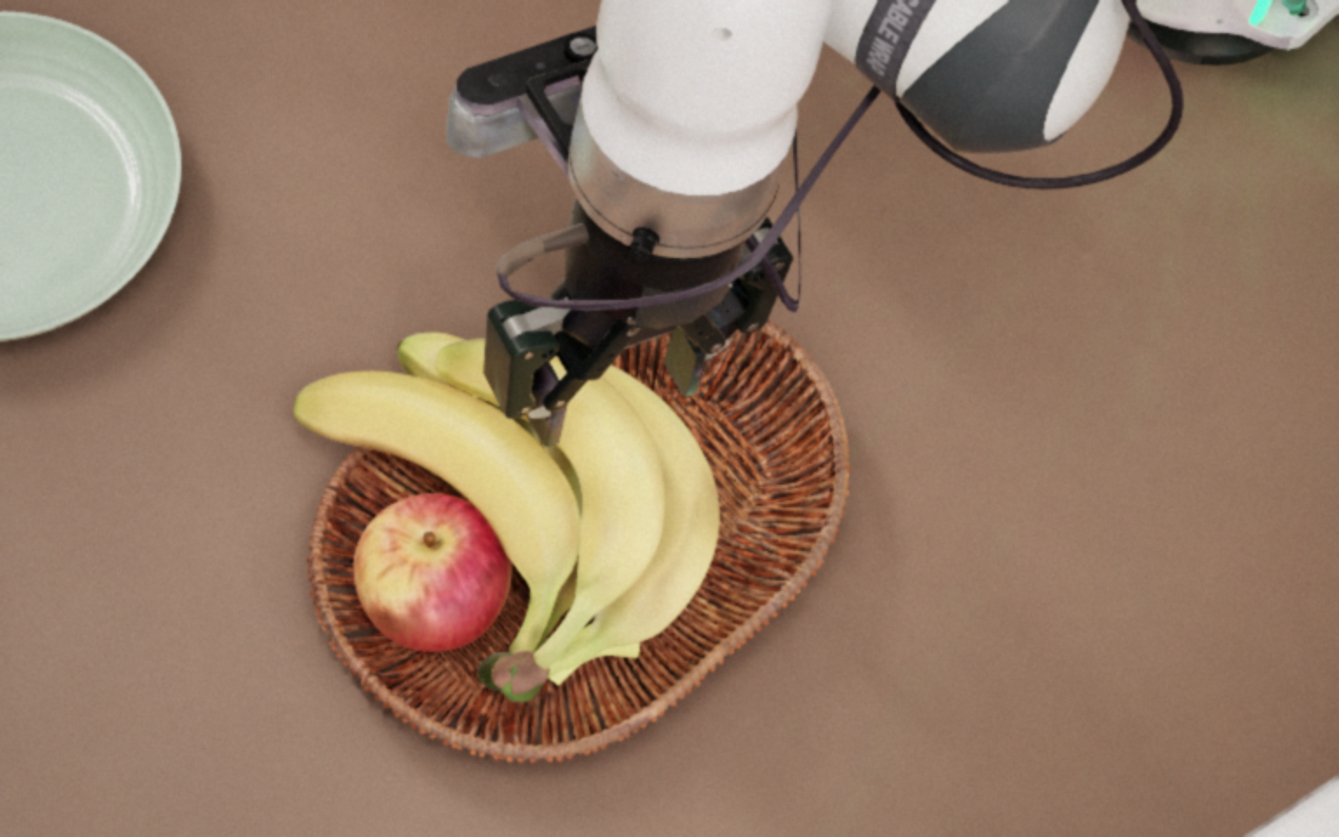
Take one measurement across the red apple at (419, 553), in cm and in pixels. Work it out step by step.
True span: about 7.6 cm
Opposite edges: (392, 504), (469, 643)
Apparent span = sqrt((469 - 392)^2 + (643 - 504)^2) = 159 px
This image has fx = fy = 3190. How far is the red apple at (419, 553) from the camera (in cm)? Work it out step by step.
Distance from the camera = focal length * true span / apparent span = 3190 * 7.6 / 159 = 152.5 cm
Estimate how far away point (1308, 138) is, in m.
1.722
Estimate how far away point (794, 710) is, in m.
1.556
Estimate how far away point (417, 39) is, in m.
1.723
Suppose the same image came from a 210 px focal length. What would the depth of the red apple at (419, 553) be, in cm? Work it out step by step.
Distance from the camera = focal length * true span / apparent span = 210 * 7.6 / 159 = 10.0 cm
